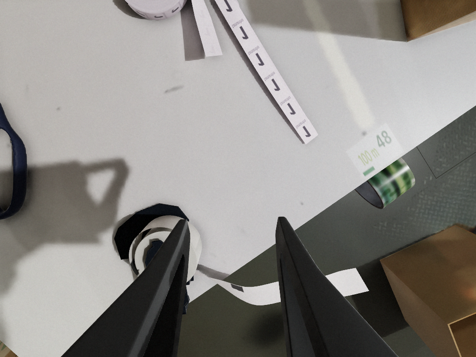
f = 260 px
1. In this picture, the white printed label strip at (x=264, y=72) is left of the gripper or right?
Right.
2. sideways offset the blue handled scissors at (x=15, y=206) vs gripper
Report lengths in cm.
Left: 21.5 cm.
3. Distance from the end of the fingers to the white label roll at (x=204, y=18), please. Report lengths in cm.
18.8 cm.
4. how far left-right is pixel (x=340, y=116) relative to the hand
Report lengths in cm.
Right: 10.2 cm.
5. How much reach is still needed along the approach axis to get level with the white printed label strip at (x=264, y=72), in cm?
16.5 cm.
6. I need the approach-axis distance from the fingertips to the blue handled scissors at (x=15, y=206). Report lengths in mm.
91 mm.
